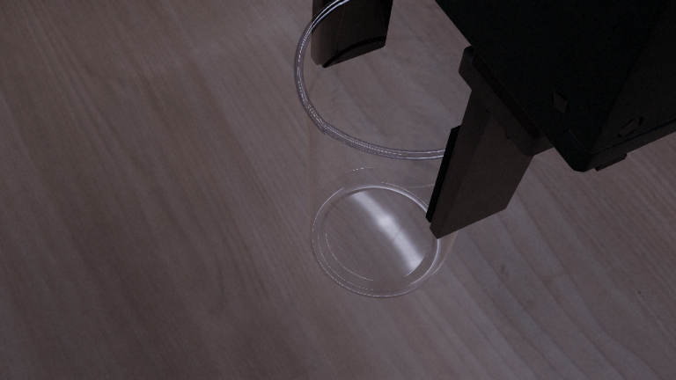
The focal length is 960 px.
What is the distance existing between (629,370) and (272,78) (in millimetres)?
186

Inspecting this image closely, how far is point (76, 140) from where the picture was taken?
38.2 centimetres

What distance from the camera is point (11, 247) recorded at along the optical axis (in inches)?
13.88

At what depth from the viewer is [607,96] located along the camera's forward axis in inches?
6.31

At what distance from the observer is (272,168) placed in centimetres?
38.2

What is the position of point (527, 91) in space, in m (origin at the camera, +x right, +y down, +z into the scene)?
(0.036, -0.019, 0.181)

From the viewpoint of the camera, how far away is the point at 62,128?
1.262ft

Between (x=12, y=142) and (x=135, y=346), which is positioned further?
(x=12, y=142)

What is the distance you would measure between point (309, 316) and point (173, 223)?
2.52 inches

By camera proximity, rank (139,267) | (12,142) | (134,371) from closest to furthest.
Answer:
1. (134,371)
2. (139,267)
3. (12,142)

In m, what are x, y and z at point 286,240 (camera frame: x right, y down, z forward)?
(-0.020, 0.019, 0.364)

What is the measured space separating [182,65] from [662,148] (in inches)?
8.14

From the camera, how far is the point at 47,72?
40.0 cm

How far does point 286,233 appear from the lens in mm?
366

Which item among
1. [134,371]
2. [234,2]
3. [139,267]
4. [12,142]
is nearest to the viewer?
[134,371]

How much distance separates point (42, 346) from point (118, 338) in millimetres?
26

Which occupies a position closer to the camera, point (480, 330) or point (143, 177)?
point (480, 330)

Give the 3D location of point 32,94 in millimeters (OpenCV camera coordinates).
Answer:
(-126, -39, 393)

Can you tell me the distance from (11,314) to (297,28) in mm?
175

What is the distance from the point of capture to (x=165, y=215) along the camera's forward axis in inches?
14.40

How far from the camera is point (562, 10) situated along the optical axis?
0.163 meters

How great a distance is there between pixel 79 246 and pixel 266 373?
86 mm
